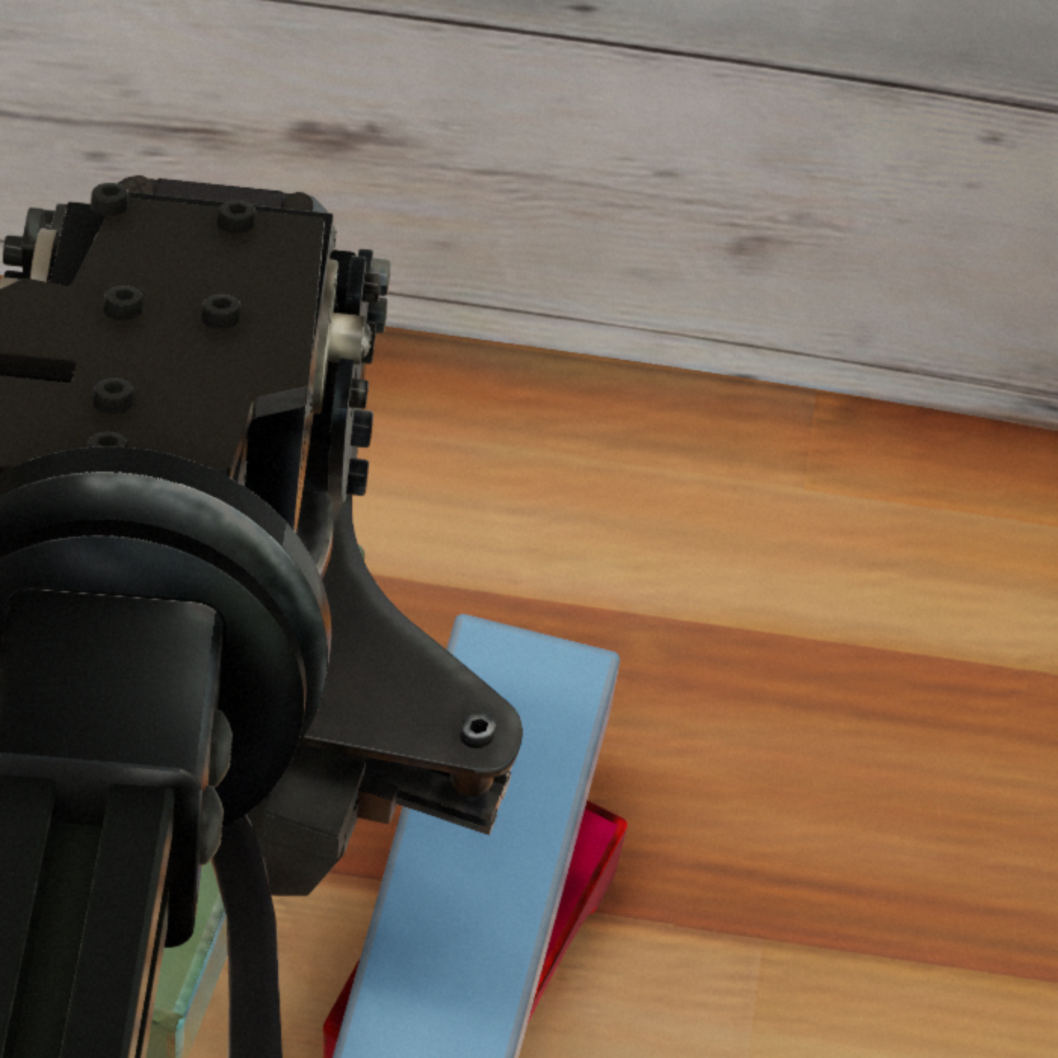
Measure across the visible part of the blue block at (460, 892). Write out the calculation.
Actual size ≈ 3.0 cm
Endpoints: (384, 872), (556, 918)
Size in the image = √((556 - 384)² + (918 - 872)²) = 178 px
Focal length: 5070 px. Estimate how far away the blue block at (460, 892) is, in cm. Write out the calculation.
Depth = focal length · actual size / size in the image = 5070 · 3.0 / 178 = 85.4 cm
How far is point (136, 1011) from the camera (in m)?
0.53
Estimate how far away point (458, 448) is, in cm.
94.3
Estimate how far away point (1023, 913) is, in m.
0.91
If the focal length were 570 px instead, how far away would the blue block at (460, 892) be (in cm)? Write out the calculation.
Depth = focal length · actual size / size in the image = 570 · 3.0 / 178 = 9.6 cm
